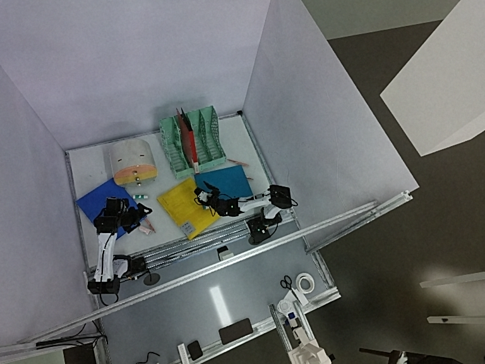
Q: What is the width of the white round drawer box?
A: 0.22 metres
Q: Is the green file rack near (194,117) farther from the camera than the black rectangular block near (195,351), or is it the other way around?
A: the green file rack
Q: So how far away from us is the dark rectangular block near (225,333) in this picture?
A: 1.53 metres
